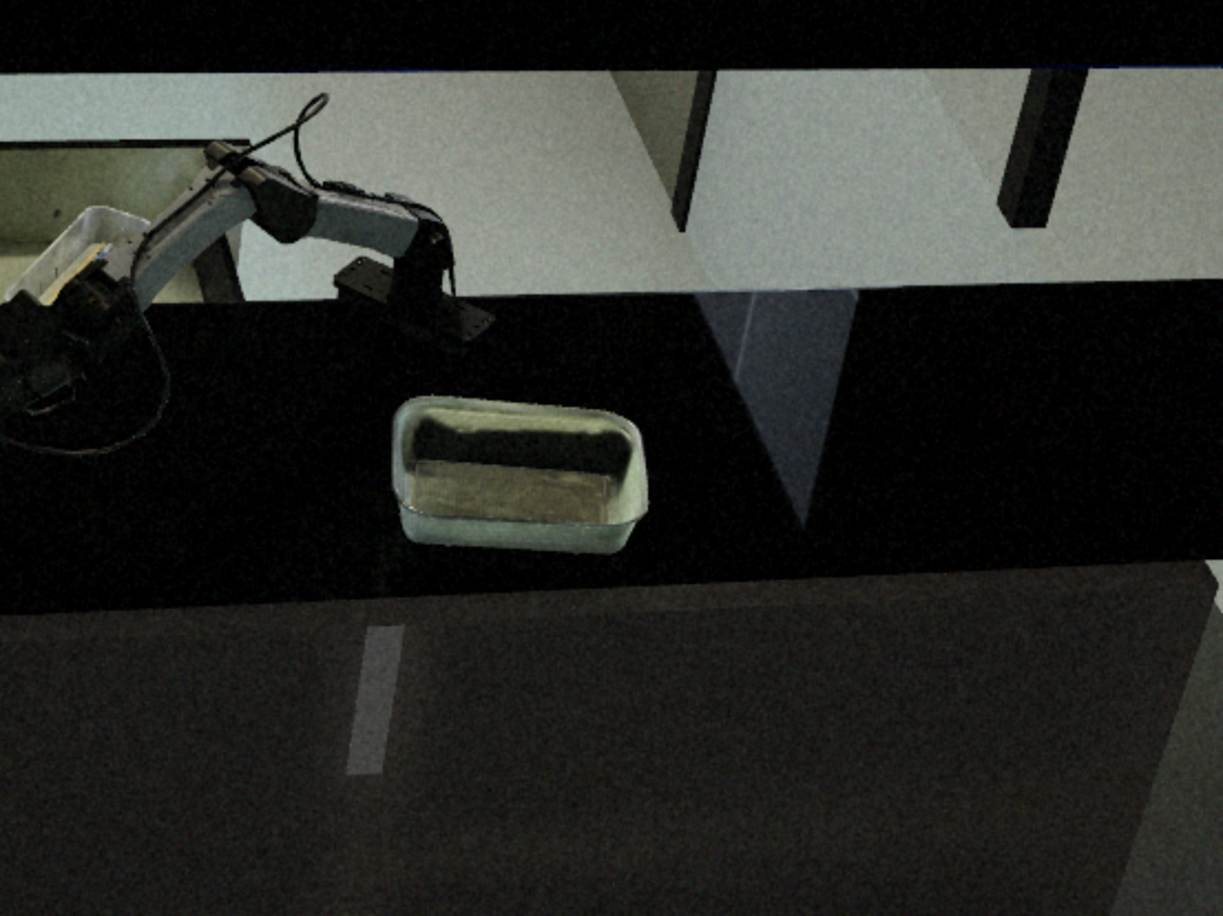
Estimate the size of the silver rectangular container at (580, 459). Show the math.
Actual size: about 28.9 cm
Edges: (391, 467), (647, 484)
Size in the image = sqrt((647 - 391)^2 + (484 - 467)^2) = 257 px
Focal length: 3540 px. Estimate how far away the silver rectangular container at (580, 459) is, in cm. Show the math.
Depth = focal length * actual size / size in the image = 3540 * 28.9 / 257 = 398.1 cm
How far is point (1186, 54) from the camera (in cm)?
367.9
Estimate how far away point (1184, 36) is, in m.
3.664
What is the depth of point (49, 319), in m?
3.832
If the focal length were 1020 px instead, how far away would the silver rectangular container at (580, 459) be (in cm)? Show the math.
Depth = focal length * actual size / size in the image = 1020 * 28.9 / 257 = 114.7 cm
